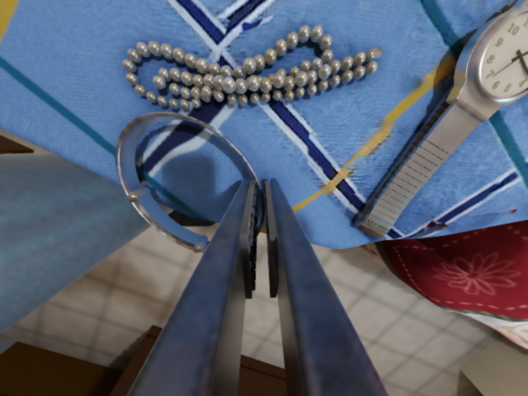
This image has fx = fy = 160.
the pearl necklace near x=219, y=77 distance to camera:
0.074 metres
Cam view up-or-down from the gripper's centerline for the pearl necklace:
up
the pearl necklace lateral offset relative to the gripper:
left by 0.018 metres
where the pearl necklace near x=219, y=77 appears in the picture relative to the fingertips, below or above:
above
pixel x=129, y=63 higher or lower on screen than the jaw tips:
higher
